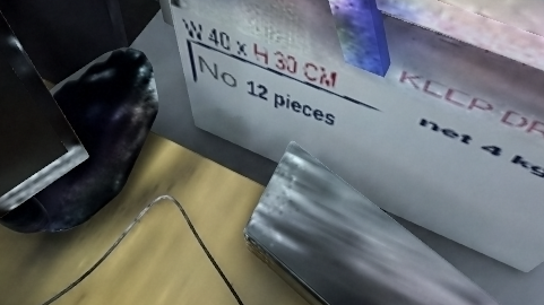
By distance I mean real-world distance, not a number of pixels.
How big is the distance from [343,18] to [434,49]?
0.219ft

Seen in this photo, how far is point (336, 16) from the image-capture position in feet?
1.252

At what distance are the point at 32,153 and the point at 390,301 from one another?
275mm

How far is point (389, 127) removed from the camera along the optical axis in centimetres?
49.3

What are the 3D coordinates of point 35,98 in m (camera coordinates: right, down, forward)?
(-0.134, -0.031, 0.325)

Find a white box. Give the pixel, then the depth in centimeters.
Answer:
(419, 78), 42.1 centimeters

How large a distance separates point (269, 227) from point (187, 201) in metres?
0.089

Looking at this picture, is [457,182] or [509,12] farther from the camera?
[457,182]

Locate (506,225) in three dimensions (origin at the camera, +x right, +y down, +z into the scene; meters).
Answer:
(0.221, 0.068, 0.543)

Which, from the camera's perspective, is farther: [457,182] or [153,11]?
[153,11]

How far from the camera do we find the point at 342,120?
519 mm

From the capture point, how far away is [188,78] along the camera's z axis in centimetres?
58.8

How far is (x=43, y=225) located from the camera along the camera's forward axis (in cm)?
47.5

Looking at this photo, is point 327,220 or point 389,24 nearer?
point 389,24

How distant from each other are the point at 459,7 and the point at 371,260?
0.208 m

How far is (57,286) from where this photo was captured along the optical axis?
0.478 metres

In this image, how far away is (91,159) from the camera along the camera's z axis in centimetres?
50.5

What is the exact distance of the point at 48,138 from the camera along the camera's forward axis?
1.168 feet
